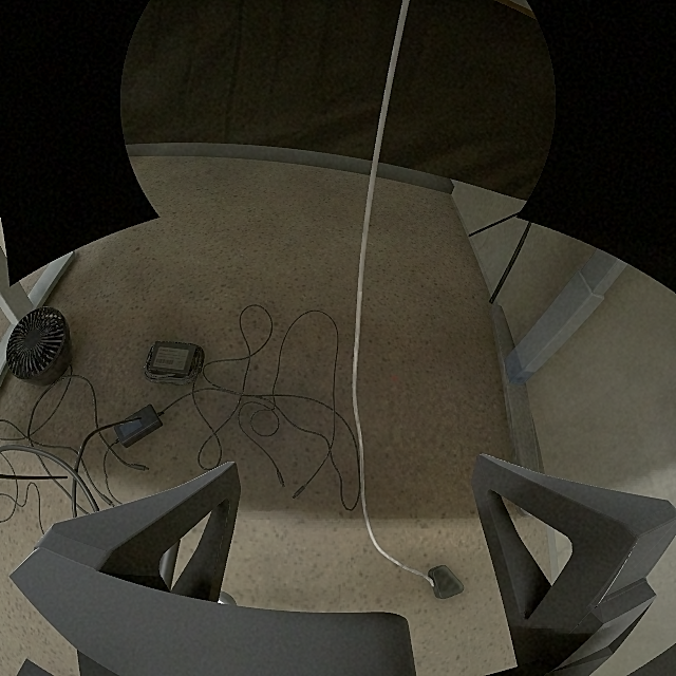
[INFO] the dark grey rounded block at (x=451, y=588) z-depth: 52.0 cm
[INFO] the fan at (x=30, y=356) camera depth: 58.7 cm
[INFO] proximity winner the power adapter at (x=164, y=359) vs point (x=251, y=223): The power adapter at (x=164, y=359)
